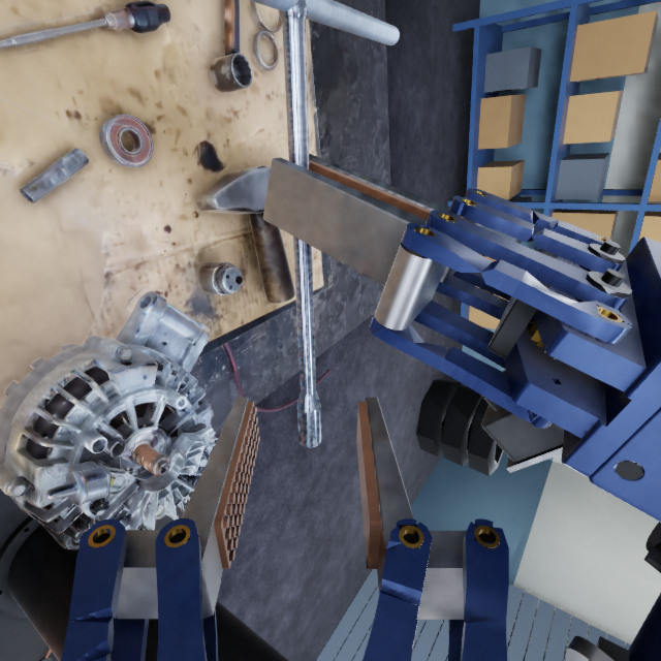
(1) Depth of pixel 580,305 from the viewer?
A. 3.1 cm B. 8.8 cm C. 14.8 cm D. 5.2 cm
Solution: B
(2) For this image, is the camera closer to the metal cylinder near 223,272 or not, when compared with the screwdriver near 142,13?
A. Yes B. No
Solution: B
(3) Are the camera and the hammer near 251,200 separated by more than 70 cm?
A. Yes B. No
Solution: B
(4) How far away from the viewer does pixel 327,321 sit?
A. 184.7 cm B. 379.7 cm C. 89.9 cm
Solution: A
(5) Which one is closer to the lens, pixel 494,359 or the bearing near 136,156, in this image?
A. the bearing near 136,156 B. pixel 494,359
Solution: B
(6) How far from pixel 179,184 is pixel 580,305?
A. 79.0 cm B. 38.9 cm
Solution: B
